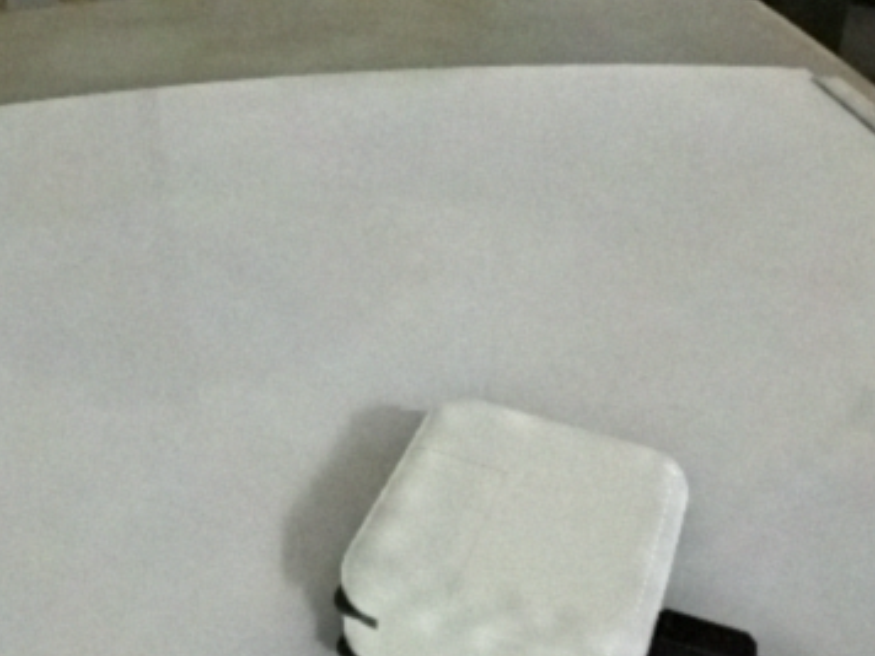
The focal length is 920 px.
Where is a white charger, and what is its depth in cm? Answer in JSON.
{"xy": [537, 635], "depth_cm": 11.5}
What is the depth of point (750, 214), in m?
0.250
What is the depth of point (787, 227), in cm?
24.5
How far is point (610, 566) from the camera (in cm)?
12.2
